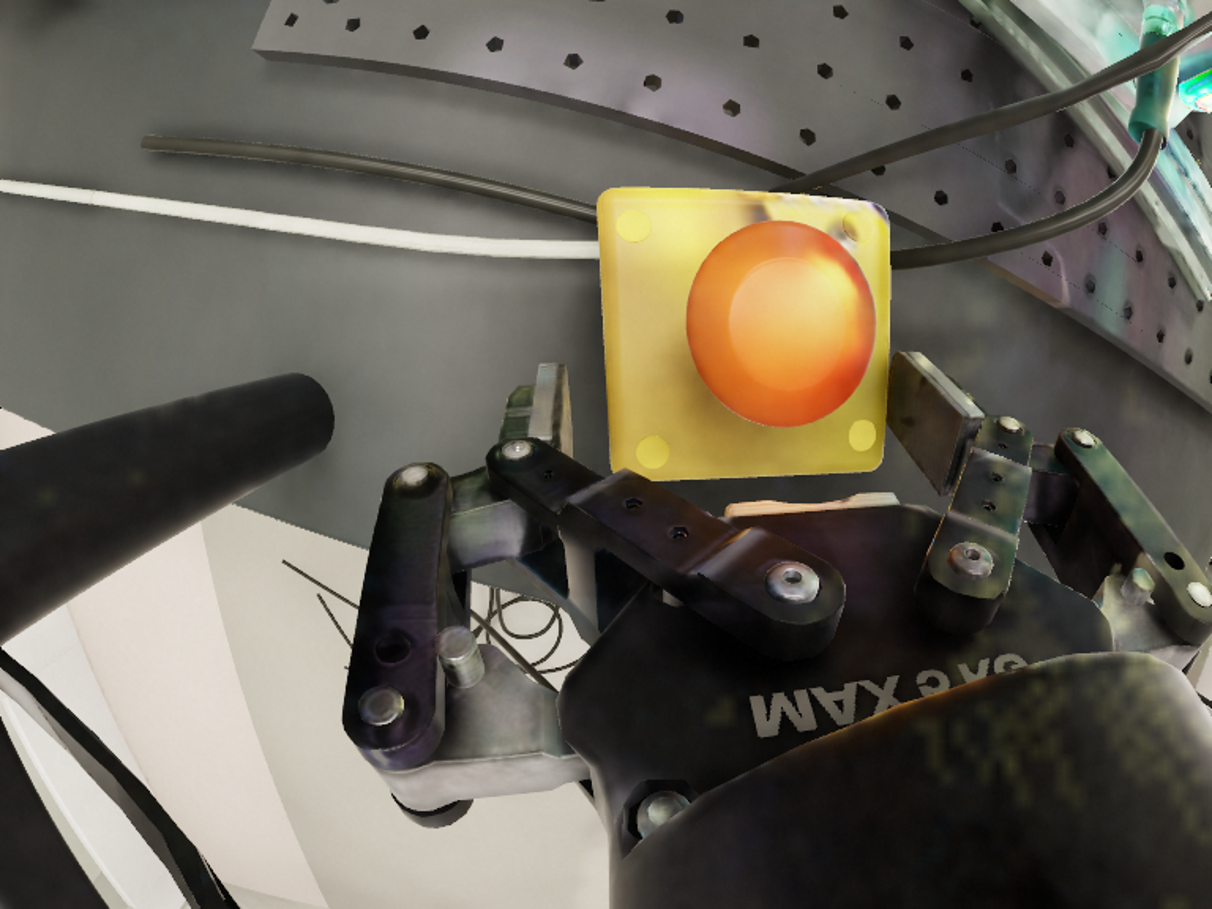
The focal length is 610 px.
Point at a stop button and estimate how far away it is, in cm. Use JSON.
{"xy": [715, 276], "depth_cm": 10.5}
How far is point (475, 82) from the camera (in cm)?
16.8
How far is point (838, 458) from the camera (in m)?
0.149
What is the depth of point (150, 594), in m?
1.036
